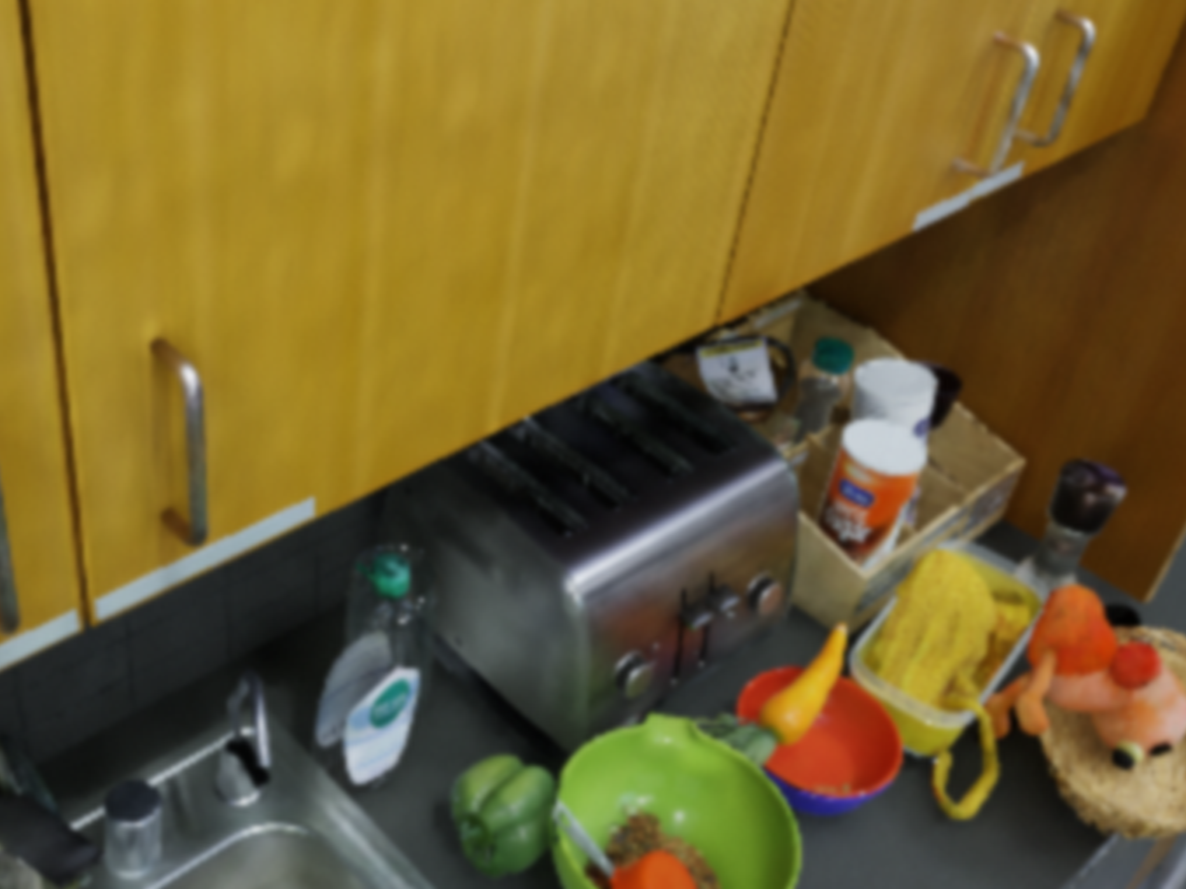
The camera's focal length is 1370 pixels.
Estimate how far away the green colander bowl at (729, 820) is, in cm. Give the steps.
Physical span ≈ 18.3 cm
Opposite edges: (570, 758), (800, 837)
Span in the image = √((800 − 570)² + (837 − 758)²) = 243 px
Depth = focal length × physical span ÷ span in the image = 1370 × 18.3 ÷ 243 = 103.2 cm
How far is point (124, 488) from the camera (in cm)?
61.0
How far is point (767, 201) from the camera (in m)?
0.856
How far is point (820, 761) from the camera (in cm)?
119.1
